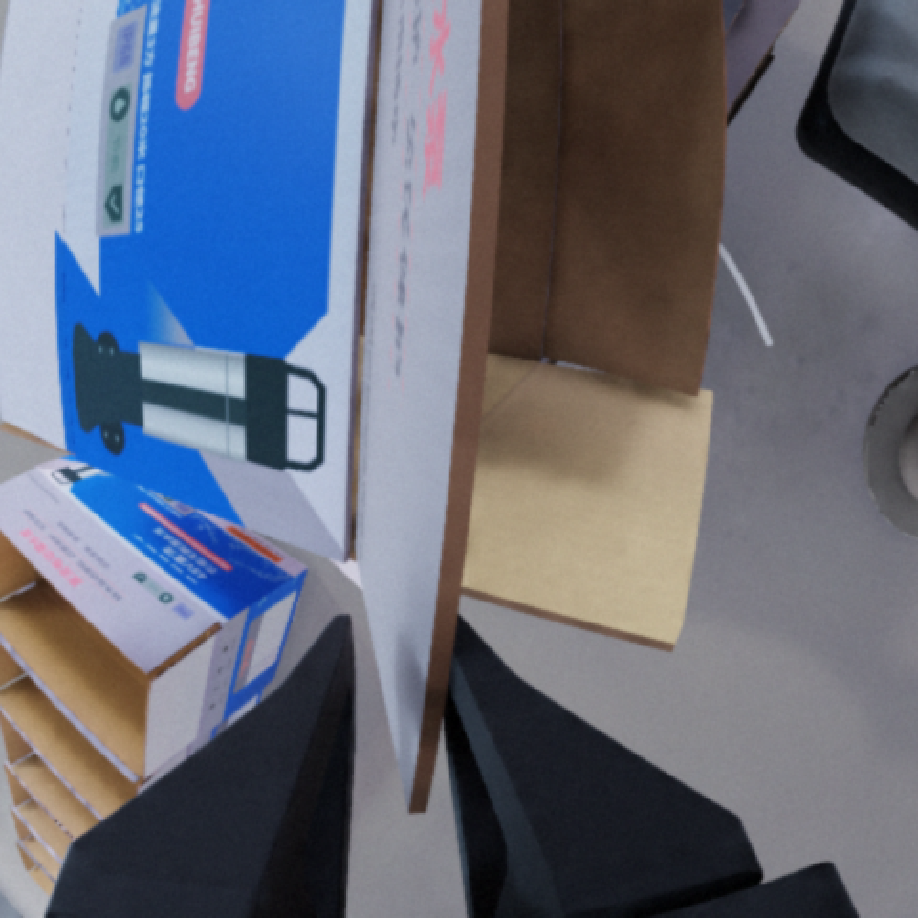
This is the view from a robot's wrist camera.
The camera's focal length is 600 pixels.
Left or right of the gripper: the spot at pixel (83, 117)? Reply in plain English.
For the spot at pixel (83, 117), it's left.

What vertical correction in the tool frame aligns the tool tip with the spot at pixel (83, 117)? Roughly is fine. Reply in plain English.
5 inches up in the tool frame.

The gripper must shift which way to line up with the spot at pixel (679, 358), left or right? Reply in plain English.
I'm going with right.

How much further along its pointing direction must the tool tip go to reach the level of the spot at pixel (83, 117)? Roughly is fine. Reply in plain English.
7 inches more.

